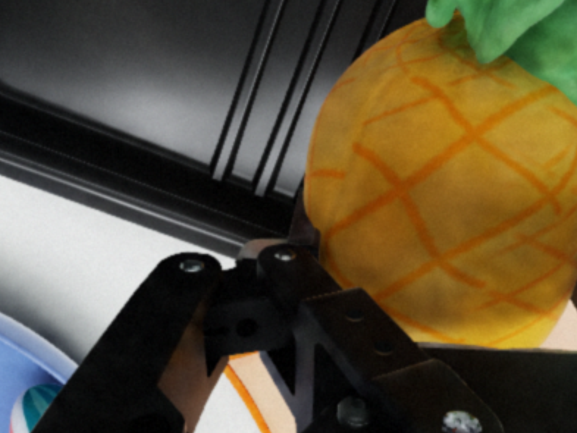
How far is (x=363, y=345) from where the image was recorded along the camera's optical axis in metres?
0.089

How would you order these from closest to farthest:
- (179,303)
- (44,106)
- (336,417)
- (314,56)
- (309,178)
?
(336,417)
(179,303)
(309,178)
(314,56)
(44,106)

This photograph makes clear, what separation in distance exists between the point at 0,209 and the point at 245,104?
117 mm

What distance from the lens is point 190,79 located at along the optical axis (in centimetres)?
21.3

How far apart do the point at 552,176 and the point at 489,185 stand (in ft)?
0.044

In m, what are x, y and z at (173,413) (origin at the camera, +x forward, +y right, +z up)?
(0.083, -0.016, -0.028)

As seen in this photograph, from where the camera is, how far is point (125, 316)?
0.103m

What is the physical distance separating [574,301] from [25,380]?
25.0cm

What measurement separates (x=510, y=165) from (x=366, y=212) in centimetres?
3.1

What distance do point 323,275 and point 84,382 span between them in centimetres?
4.8

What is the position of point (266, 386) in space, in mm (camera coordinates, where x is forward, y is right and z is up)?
(273, -10, -81)

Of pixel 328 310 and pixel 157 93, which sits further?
pixel 157 93

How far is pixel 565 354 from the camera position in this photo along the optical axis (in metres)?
0.097

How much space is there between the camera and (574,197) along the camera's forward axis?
0.391ft

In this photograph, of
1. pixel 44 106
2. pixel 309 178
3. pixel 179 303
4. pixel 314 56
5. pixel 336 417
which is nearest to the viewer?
pixel 336 417

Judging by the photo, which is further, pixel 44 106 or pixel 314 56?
pixel 44 106

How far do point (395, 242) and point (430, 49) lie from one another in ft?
0.145

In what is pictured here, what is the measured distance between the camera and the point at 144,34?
20.8 cm

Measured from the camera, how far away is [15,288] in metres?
0.266

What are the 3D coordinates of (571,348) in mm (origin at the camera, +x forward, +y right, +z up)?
(248, 126, -59)

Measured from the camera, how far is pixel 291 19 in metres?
0.200

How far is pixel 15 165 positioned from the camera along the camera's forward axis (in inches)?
8.04

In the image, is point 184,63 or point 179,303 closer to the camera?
point 179,303
